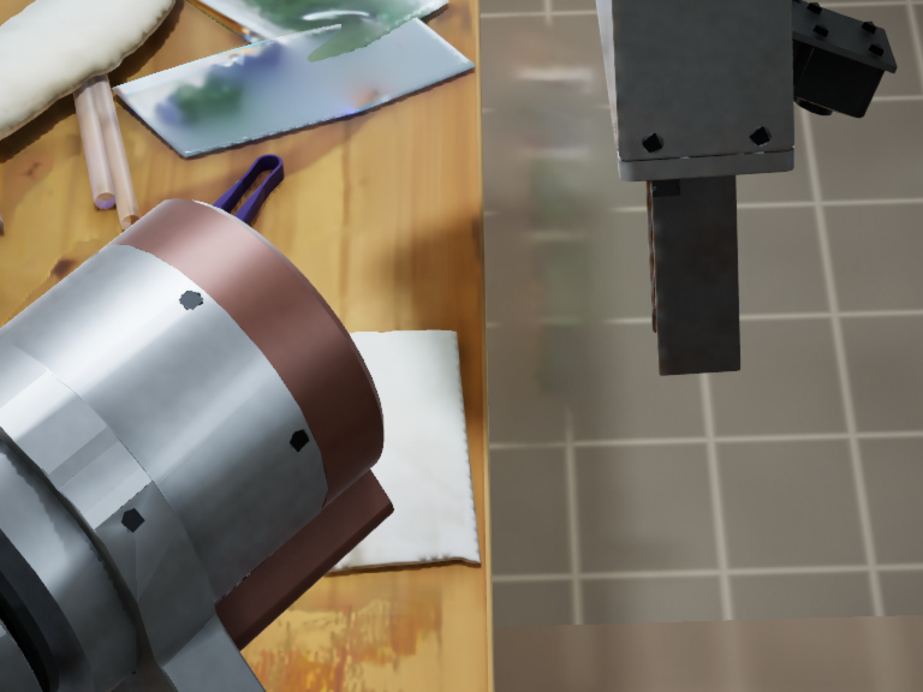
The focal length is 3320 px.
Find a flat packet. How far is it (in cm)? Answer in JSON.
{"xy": [192, 95], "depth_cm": 147.7}
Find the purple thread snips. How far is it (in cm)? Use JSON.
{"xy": [258, 163], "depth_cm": 143.7}
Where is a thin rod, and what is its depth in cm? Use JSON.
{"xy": [105, 112], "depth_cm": 146.5}
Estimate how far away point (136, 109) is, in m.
1.472
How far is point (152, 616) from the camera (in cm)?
59.9
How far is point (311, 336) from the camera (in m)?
0.613
